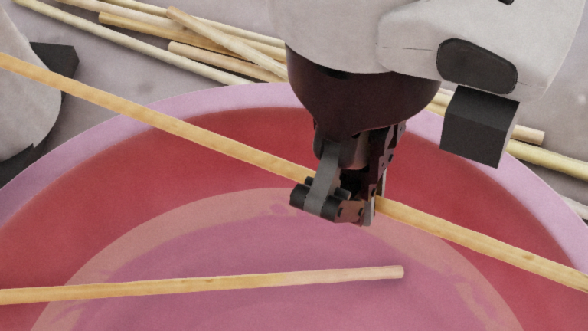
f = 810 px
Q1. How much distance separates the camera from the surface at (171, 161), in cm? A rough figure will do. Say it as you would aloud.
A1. Sixty-four centimetres.

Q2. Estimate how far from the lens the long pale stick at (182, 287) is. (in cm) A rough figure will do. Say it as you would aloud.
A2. Fifty-nine centimetres.

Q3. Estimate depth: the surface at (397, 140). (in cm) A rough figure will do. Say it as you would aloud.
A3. Forty-four centimetres.

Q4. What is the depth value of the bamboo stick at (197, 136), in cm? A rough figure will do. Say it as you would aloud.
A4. Fifty-one centimetres.

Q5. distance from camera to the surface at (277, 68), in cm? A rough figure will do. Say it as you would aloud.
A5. Seventy-eight centimetres.

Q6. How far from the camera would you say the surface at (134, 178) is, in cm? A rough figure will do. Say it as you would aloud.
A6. Sixty-four centimetres.

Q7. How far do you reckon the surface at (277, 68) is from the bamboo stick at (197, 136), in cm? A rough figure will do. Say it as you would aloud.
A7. Twenty-eight centimetres.

